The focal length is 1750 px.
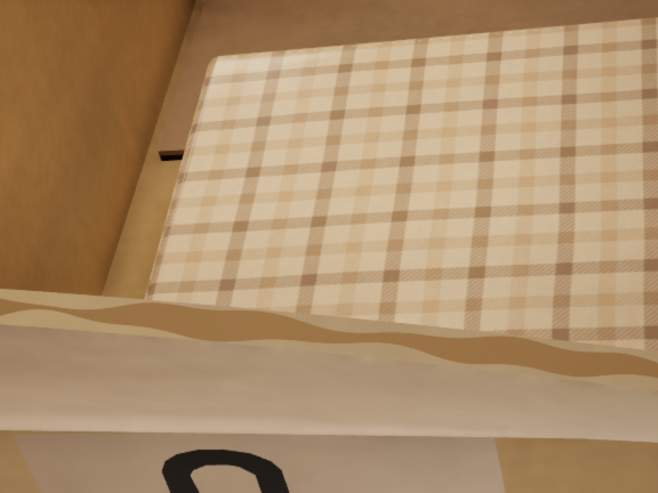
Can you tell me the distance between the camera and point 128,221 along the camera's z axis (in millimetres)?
347

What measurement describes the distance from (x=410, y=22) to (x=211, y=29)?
0.045 meters

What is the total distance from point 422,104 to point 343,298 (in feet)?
0.155

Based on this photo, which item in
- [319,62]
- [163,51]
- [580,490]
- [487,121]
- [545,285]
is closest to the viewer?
[580,490]

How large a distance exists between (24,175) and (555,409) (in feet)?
0.676

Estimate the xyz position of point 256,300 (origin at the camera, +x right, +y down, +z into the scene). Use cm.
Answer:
(-1.1, 0.9, 27.8)

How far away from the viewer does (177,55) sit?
38.4cm

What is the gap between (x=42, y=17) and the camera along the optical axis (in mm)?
306

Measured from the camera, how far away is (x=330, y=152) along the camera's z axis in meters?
0.301

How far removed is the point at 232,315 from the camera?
0.098m

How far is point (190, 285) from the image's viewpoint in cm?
28.4

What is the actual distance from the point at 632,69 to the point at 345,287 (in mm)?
66

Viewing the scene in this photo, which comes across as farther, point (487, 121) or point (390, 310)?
point (487, 121)

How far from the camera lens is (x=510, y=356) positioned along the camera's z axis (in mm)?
95

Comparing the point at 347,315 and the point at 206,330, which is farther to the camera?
the point at 347,315

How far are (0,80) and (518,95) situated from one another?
0.288 ft

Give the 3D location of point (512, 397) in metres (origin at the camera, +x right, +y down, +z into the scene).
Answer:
(0.011, 0.009, 0.101)

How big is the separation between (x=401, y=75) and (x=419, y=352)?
0.220 m

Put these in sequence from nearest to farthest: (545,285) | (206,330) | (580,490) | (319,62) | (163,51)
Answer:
(206,330) → (580,490) → (545,285) → (319,62) → (163,51)

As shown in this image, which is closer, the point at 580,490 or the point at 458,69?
the point at 580,490

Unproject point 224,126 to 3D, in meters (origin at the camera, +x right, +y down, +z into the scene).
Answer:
(-0.019, -0.022, 0.313)

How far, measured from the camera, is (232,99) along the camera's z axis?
1.044 ft

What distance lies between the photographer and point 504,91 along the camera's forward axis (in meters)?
0.303
